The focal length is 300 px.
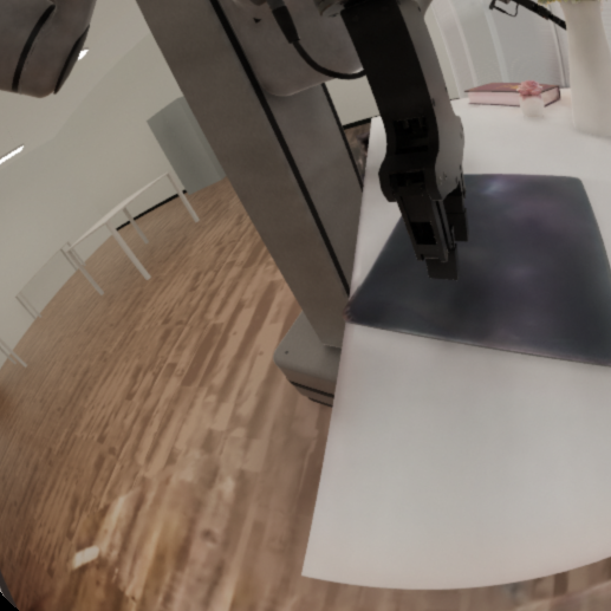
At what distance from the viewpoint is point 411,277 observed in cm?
23.4

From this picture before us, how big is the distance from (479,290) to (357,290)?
100 millimetres

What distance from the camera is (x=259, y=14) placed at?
259 mm

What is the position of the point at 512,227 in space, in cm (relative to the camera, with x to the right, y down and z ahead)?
(18.6, -6.9, 22.2)

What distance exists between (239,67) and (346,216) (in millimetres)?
362

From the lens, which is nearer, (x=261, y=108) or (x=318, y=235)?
(x=261, y=108)

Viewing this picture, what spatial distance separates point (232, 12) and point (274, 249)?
18.35 inches

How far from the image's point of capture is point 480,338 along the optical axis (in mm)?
168

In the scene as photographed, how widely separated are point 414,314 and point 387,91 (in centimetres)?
14.9

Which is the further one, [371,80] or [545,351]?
[545,351]

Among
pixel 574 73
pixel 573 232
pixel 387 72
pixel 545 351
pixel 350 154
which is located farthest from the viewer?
pixel 350 154

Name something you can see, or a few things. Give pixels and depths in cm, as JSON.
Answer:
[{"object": "maroon book", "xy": [498, 90], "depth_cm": 49.1}, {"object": "white vase", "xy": [589, 95], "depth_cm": 23.6}]

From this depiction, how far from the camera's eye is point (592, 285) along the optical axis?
0.478 ft

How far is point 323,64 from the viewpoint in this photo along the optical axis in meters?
0.300

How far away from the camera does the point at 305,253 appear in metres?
0.592

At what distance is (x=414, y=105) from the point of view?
100 mm

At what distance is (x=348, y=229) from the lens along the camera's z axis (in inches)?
24.13

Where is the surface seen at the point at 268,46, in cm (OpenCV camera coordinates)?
(-5.5, -35.1, 30.4)
